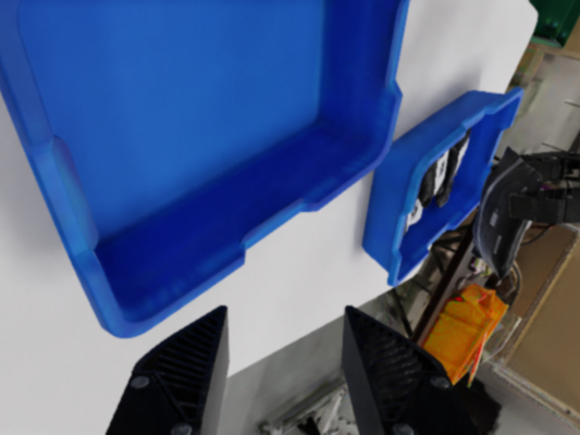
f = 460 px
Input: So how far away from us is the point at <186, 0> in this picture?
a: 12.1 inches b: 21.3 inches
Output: a
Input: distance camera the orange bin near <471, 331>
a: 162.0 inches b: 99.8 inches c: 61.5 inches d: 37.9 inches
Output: c
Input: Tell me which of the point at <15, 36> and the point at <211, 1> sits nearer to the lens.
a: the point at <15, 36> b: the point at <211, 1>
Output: a
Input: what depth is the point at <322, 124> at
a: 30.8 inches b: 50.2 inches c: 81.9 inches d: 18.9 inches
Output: d
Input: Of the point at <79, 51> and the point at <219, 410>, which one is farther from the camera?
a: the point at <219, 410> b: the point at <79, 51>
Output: b
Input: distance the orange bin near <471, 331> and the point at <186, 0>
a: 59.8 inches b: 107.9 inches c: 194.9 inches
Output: a
